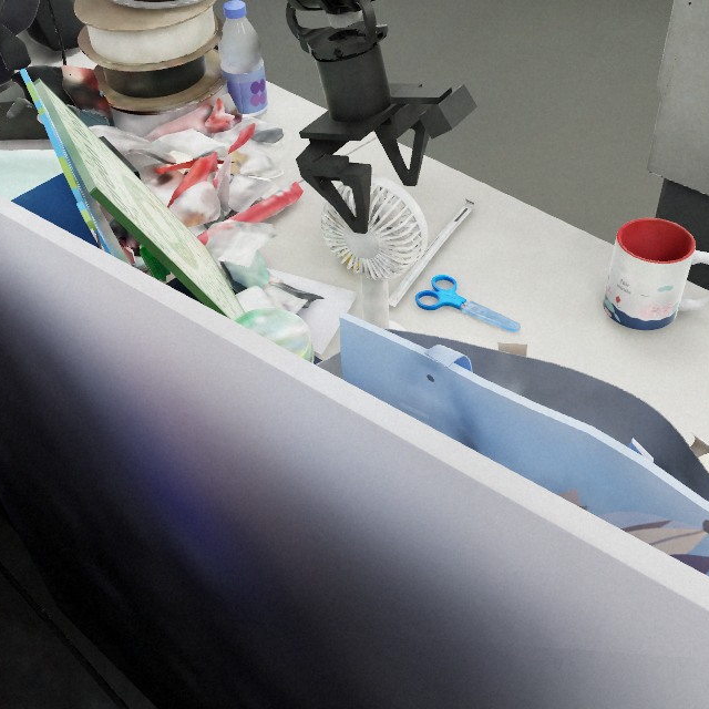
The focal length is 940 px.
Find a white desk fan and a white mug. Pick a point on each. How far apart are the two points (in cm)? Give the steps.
White desk fan: pixel (391, 240), depth ≈ 90.7 cm
White mug: pixel (639, 246), depth ≈ 104.6 cm
Gap across the image ≈ 28.5 cm
Depth gap = 104.6 − 90.7 = 13.9 cm
Total distance = √(gap across the image² + depth gap²) = √(28.5² + 13.9²) = 31.7 cm
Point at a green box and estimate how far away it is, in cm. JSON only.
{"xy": [122, 203], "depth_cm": 82.6}
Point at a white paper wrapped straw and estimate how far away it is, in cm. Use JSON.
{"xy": [451, 225], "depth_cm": 116.9}
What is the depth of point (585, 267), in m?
1.116
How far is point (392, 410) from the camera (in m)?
0.539
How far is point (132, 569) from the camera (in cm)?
116.5
